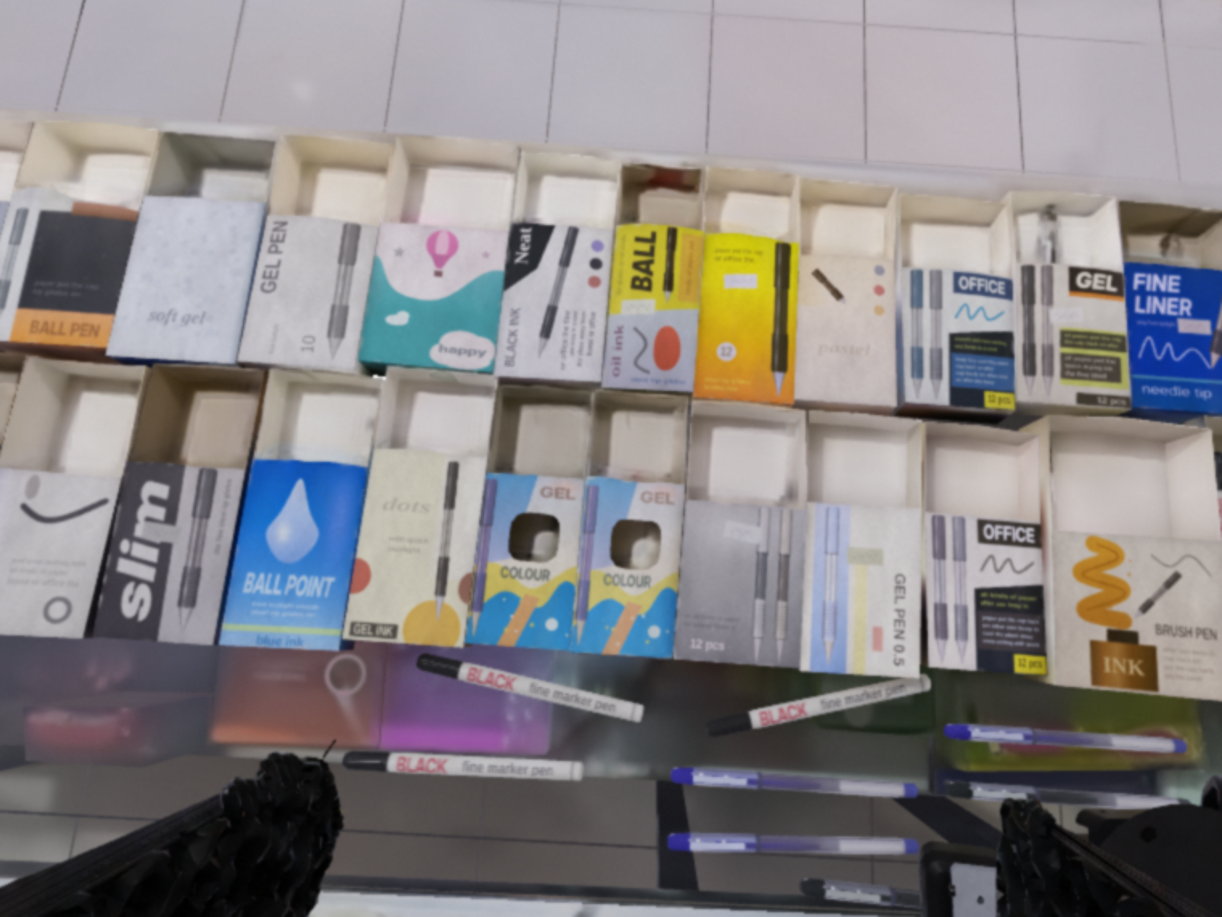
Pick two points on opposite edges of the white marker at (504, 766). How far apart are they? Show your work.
Physical size ≈ 10.7 cm
Opposite edges: (389, 762), (581, 770)
Size in the image = √((581 − 389)² + (770 − 762)²) = 192 px
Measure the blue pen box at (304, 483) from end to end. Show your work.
Physical size ≈ 16.8 cm
Opposite edges: (286, 648), (317, 370)
Size in the image = √((317 − 286)² + (648 − 370)²) = 280 px
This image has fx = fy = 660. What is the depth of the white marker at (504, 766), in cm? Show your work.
Distance from the camera = focal length × physical size ÷ size in the image = 660 × 10.7 ÷ 192 = 36.8 cm
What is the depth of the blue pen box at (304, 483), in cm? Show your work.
Distance from the camera = focal length × physical size ÷ size in the image = 660 × 16.8 ÷ 280 = 39.6 cm
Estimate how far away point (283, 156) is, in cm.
42.6
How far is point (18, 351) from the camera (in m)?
0.403
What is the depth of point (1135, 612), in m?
0.370
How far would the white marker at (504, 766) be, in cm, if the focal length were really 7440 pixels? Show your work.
Distance from the camera = focal length × physical size ÷ size in the image = 7440 × 10.7 ÷ 192 = 414.6 cm
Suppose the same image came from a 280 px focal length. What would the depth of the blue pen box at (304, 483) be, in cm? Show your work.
Distance from the camera = focal length × physical size ÷ size in the image = 280 × 16.8 ÷ 280 = 16.8 cm
